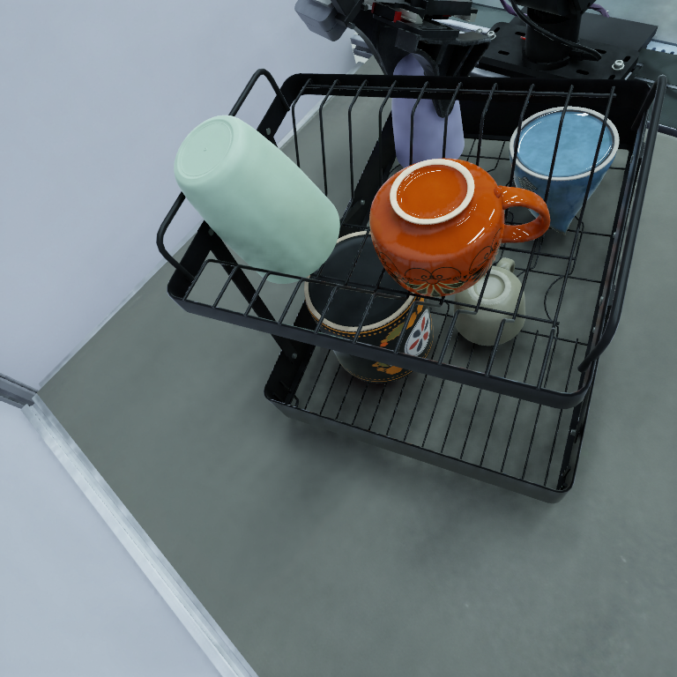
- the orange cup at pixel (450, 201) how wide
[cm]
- 8.2 centimeters.
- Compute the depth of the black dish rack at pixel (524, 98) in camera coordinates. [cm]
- 32.6 centimeters.
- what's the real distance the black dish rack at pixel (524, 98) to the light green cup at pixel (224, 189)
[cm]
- 20.6 centimeters.
